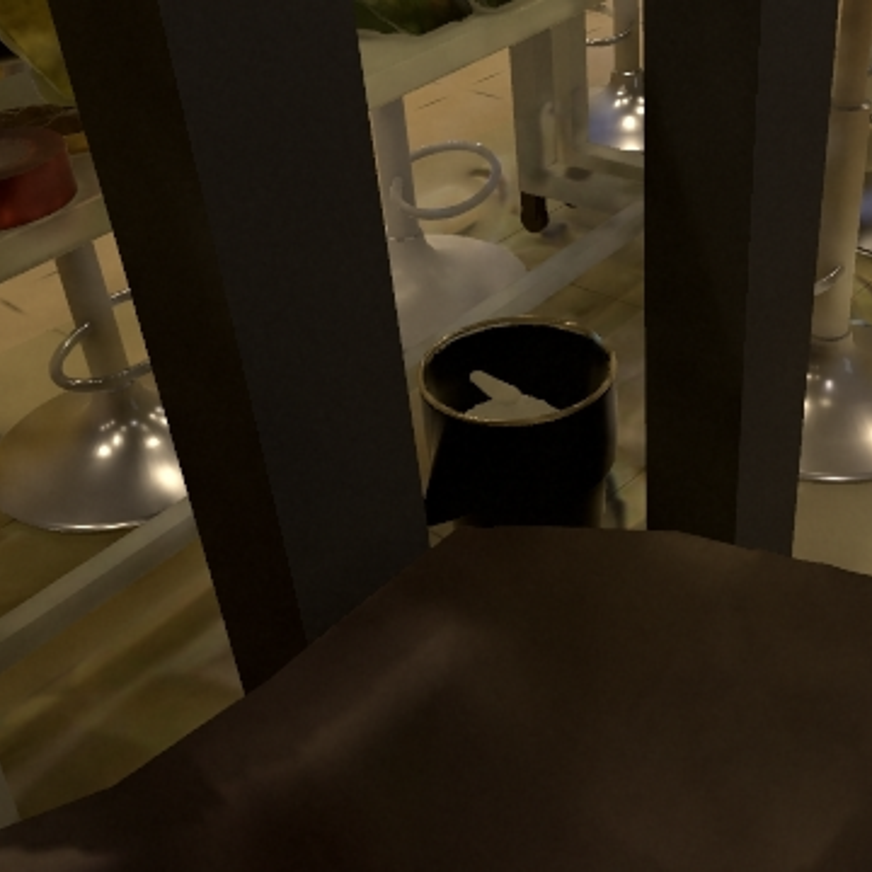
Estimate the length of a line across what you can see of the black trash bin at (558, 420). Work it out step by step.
True span: about 21.2 cm
Opposite edges: (421, 423), (617, 420)
Span in pixels = sqrt((617 - 421)^2 + (423 - 420)^2) = 196 px
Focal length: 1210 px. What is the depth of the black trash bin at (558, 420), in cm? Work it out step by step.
Depth = focal length * true span / span in pixels = 1210 * 21.2 / 196 = 130.9 cm
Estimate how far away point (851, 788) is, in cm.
65.2
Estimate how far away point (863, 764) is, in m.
0.658
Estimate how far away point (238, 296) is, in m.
0.657
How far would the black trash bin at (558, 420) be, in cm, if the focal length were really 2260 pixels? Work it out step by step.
Depth = focal length * true span / span in pixels = 2260 * 21.2 / 196 = 244.4 cm
